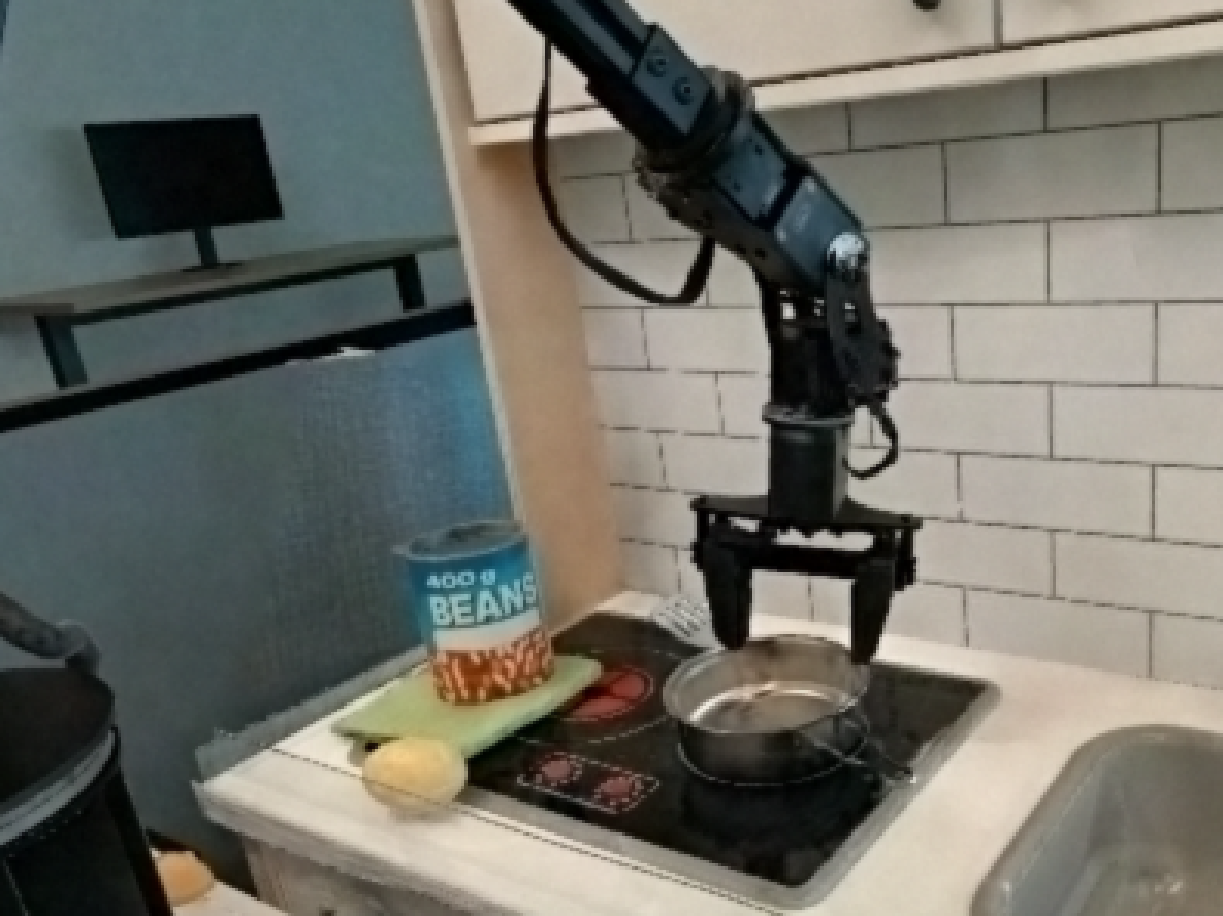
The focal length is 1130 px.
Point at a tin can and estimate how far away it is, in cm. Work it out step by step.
Location: (472, 629)
Edges: (469, 557), (498, 699)
Size in the image = sqrt((498 - 469)^2 + (699 - 557)^2) = 145 px
Actual size ≈ 7.6 cm
Depth = focal length * actual size / size in the image = 1130 * 7.6 / 145 = 59.2 cm
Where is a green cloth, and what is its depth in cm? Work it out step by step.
Location: (413, 694)
Edges: (341, 719), (559, 703)
Size in the image = sqrt((559 - 341)^2 + (719 - 703)^2) = 219 px
Actual size ≈ 11.7 cm
Depth = focal length * actual size / size in the image = 1130 * 11.7 / 219 = 60.4 cm
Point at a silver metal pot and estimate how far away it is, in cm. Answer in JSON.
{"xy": [722, 704], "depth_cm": 56.7}
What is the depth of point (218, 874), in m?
0.66
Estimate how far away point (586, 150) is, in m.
0.64
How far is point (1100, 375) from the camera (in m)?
0.52
